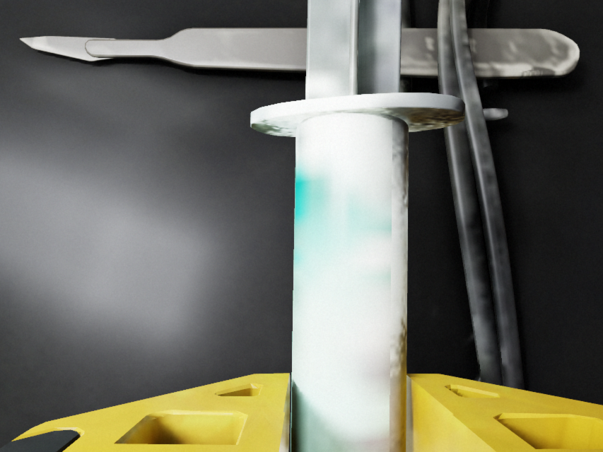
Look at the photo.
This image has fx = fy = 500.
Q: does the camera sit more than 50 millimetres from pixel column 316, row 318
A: Yes.
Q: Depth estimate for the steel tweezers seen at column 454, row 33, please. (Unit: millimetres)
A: 124 millimetres.
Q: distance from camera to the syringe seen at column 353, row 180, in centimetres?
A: 6.7 centimetres.
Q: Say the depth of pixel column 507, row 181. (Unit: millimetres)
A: 132 millimetres.
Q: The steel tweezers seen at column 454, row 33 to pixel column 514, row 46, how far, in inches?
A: 0.6 inches.
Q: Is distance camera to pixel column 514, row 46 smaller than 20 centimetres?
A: Yes.
